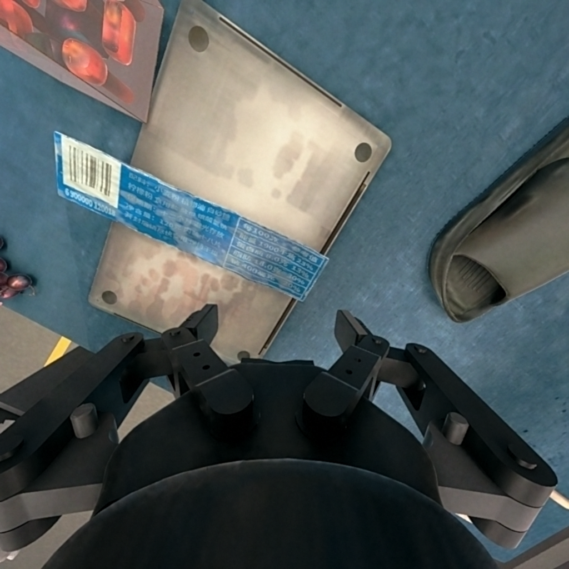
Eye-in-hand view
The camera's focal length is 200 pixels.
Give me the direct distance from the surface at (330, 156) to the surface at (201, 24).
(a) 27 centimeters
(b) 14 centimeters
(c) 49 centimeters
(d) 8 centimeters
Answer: b
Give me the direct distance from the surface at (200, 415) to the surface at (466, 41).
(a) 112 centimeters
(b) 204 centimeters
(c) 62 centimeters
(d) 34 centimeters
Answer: d
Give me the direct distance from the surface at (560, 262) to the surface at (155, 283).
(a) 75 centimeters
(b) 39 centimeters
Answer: b
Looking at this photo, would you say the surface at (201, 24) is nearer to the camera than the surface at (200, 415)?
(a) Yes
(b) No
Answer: b
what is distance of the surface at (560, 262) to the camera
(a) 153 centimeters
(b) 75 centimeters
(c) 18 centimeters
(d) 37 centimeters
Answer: c
